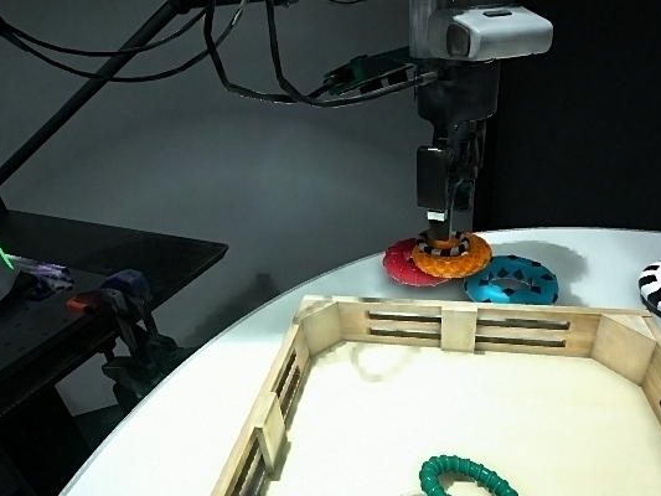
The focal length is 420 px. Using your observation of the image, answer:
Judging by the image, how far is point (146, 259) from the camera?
646 mm

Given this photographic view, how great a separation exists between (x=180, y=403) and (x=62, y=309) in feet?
0.788

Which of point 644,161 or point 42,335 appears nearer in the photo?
point 42,335

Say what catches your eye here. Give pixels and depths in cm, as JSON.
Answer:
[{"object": "green ring", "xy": [435, 490], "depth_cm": 25.1}]

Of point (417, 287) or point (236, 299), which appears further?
point (236, 299)

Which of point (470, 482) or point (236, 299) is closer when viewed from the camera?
point (470, 482)

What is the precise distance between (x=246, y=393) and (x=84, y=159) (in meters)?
1.323

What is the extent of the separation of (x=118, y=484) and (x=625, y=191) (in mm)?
1424

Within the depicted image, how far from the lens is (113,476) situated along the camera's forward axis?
32.9 centimetres

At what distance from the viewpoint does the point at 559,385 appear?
1.148 ft

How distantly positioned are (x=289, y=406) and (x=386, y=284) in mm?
209

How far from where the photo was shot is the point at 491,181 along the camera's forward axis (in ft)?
6.120

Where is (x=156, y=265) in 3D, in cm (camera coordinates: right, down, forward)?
(-25.3, 2.6, 62.4)

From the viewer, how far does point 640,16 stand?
3.566ft

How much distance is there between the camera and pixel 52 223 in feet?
2.720

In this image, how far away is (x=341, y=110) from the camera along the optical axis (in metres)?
1.563

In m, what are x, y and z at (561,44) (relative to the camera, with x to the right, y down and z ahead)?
(0.744, -0.658, 1.351)

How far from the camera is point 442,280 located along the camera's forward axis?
49.2cm
